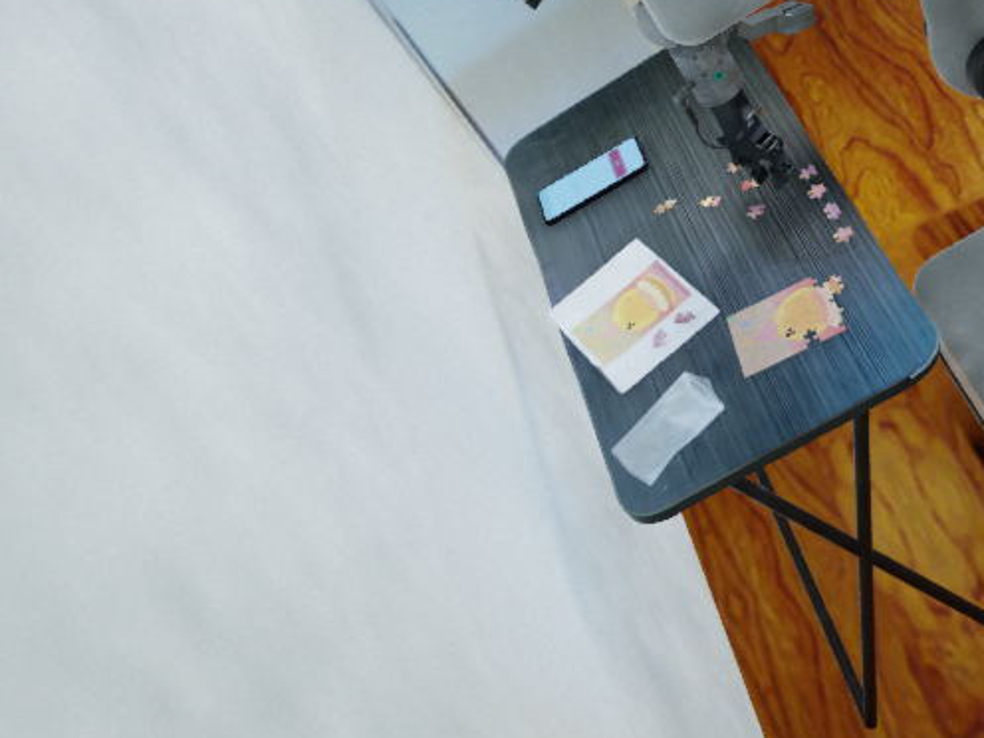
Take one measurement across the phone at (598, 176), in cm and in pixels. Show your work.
True size: about 16.1 cm
Edges: (541, 210), (644, 150)
Size in the image = sqrt((644 - 541)^2 + (210 - 150)^2) = 119 px
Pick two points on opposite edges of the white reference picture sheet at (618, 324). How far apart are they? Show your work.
True size: about 15.2 cm
Edges: (583, 355), (678, 274)
Size in the image = sqrt((678 - 583)^2 + (355 - 274)^2) = 125 px
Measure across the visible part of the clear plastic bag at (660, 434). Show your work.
True size: about 13.4 cm
Edges: (626, 470), (709, 384)
Size in the image = sqrt((709 - 626)^2 + (470 - 384)^2) = 120 px
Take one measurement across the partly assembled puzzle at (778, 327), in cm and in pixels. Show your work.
True size: about 11.8 cm
Edges: (736, 349), (831, 301)
Size in the image = sqrt((831 - 736)^2 + (349 - 301)^2) = 106 px
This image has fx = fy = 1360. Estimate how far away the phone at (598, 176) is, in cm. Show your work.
Depth = focal length * true size / size in the image = 1360 * 16.1 / 119 = 184.0 cm
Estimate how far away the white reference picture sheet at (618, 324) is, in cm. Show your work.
Depth = focal length * true size / size in the image = 1360 * 15.2 / 125 = 165.4 cm
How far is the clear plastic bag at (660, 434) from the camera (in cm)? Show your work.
Depth = focal length * true size / size in the image = 1360 * 13.4 / 120 = 151.9 cm
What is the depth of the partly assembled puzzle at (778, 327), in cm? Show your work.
Depth = focal length * true size / size in the image = 1360 * 11.8 / 106 = 151.4 cm
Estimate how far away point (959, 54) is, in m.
1.586
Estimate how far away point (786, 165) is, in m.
1.594
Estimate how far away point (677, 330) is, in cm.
160.4
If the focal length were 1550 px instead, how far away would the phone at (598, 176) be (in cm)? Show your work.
Depth = focal length * true size / size in the image = 1550 * 16.1 / 119 = 209.7 cm
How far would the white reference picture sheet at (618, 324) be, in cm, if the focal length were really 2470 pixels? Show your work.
Depth = focal length * true size / size in the image = 2470 * 15.2 / 125 = 300.4 cm
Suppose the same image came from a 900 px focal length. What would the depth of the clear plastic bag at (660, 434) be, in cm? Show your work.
Depth = focal length * true size / size in the image = 900 * 13.4 / 120 = 100.5 cm
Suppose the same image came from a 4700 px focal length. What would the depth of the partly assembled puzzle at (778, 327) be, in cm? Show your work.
Depth = focal length * true size / size in the image = 4700 * 11.8 / 106 = 523.2 cm
